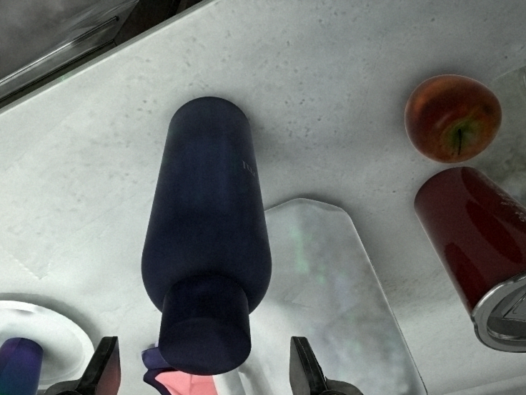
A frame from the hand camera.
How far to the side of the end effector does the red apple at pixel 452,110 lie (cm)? right: 17.4
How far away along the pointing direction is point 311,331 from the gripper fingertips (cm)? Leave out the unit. 8.5
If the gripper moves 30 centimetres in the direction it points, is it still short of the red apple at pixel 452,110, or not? no
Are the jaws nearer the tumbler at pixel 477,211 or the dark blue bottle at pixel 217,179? dark blue bottle
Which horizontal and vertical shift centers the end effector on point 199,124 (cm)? left: 0.7, up: 9.0
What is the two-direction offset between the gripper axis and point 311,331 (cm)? right: 6.8, down: 4.2
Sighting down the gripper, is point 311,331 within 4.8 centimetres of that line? no
